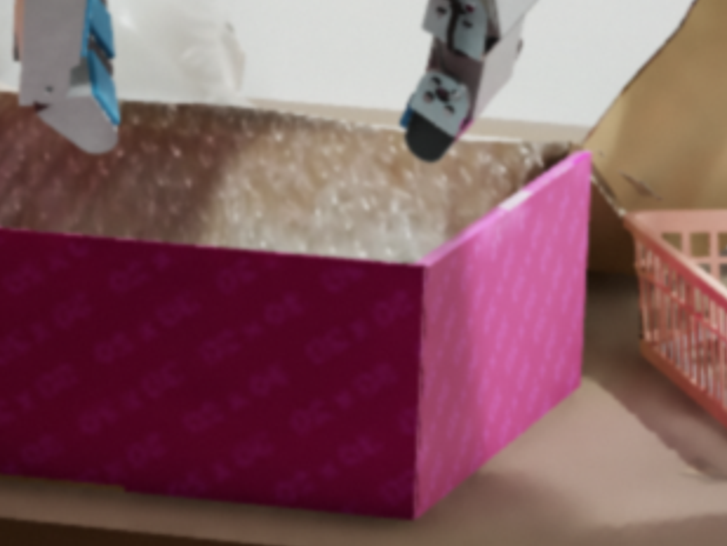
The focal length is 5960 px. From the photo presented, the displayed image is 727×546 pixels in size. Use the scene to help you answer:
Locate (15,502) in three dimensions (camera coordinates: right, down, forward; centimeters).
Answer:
(-11.2, 7.4, 191.5)

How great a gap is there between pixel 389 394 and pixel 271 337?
0.138 feet

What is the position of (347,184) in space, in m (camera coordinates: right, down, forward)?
(-0.006, -0.031, 2.110)

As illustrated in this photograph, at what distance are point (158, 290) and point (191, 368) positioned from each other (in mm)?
27

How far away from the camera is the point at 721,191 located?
7.307ft

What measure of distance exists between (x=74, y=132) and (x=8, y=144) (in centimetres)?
11.3

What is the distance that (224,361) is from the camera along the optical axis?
1.91m

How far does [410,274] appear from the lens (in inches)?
74.47

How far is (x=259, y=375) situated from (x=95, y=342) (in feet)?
0.18

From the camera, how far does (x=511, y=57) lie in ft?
6.51

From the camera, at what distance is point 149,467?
1.93 m

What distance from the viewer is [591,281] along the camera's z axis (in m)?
2.28

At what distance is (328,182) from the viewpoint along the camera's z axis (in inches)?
83.13

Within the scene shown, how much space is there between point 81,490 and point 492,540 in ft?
0.46

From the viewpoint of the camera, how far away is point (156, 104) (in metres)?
2.13

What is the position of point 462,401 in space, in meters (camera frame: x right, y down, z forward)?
(0.032, 0.042, 1.950)

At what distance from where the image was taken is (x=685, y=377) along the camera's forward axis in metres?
2.10
